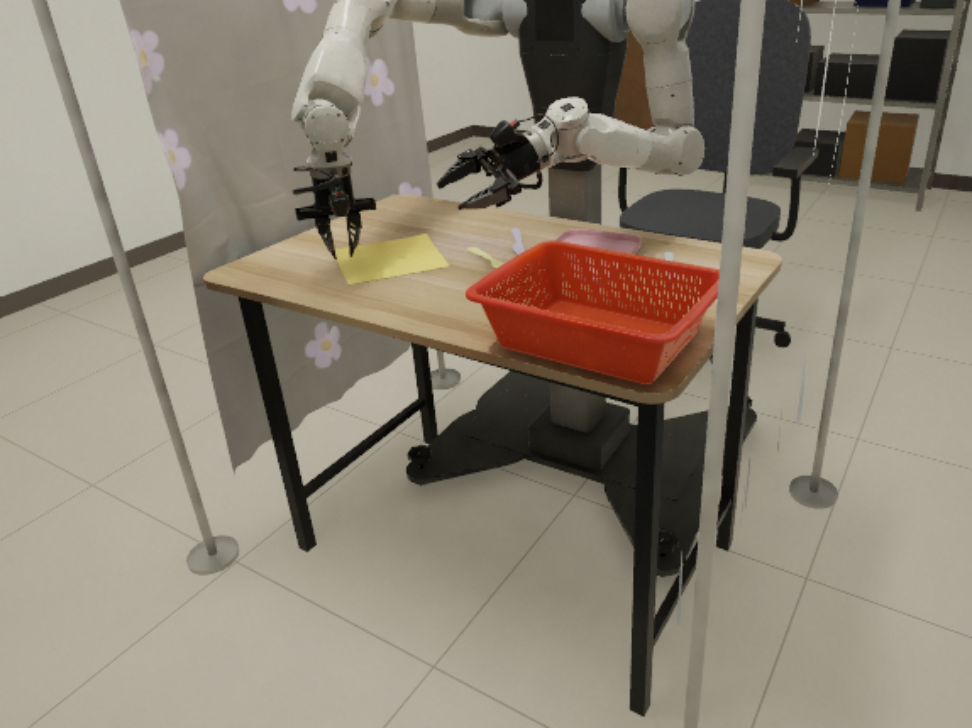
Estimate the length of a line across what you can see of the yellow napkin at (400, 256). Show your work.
True size ≈ 20.0 cm
Opposite edges: (340, 267), (438, 250)
Size in pixels = √((438 - 340)² + (267 - 250)²) = 99 px
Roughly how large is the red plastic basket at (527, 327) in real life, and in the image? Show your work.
True size ≈ 35.2 cm
Opposite edges: (467, 288), (697, 329)
Size in pixels = √((697 - 467)² + (329 - 288)²) = 234 px
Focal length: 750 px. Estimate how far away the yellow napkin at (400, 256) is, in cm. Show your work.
Depth = focal length · true size / size in pixels = 750 · 20.0 / 99 = 151.5 cm
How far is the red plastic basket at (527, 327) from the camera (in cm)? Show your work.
Depth = focal length · true size / size in pixels = 750 · 35.2 / 234 = 112.8 cm
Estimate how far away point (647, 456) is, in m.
1.149
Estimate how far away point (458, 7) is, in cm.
157.6
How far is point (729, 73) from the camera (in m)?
2.514
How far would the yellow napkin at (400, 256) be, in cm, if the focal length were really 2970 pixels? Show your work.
Depth = focal length · true size / size in pixels = 2970 · 20.0 / 99 = 600.0 cm
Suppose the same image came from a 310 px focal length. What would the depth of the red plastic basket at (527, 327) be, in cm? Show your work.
Depth = focal length · true size / size in pixels = 310 · 35.2 / 234 = 46.6 cm
